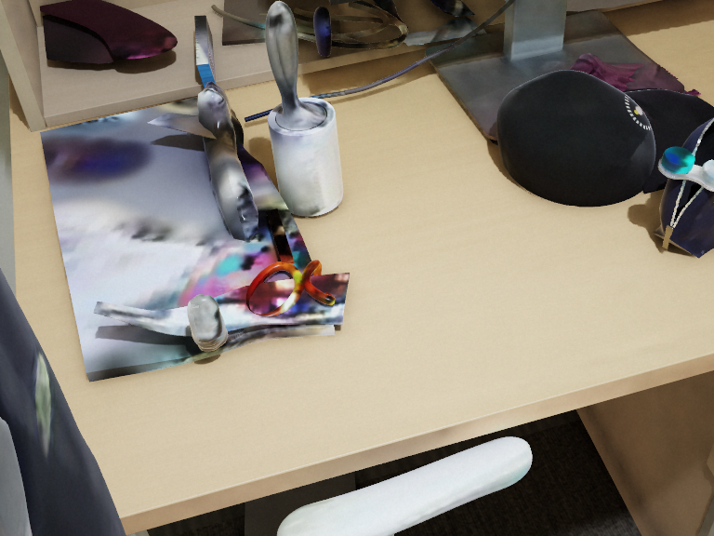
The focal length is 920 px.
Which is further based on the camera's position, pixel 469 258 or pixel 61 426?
pixel 469 258

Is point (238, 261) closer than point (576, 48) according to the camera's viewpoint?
Yes

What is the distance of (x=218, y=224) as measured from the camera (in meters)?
0.93

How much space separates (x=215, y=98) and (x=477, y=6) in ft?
1.39

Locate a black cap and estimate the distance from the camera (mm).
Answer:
(570, 154), 912 mm

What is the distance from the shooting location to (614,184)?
3.052 ft

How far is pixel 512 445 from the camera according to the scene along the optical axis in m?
0.80

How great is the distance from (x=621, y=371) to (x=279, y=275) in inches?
12.81

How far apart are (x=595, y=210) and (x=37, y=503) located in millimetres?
668

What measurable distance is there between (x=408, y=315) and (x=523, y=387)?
129 millimetres

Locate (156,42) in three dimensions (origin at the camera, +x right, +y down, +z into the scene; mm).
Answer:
(-246, -277, 1134)

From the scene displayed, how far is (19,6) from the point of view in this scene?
44.64 inches

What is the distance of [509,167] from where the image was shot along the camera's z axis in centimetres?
97.3

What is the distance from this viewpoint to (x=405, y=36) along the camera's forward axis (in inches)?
43.72

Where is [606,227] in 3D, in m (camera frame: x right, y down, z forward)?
(0.251, -0.041, 0.926)

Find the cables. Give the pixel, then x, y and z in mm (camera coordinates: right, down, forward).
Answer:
(387, 16), at (38, -314, 1149)

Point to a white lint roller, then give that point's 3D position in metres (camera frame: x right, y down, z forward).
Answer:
(306,127), at (-0.049, -0.136, 0.890)

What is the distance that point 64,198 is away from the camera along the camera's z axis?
3.190ft

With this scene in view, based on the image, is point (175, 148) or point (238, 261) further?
point (175, 148)

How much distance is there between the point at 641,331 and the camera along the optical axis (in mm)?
826
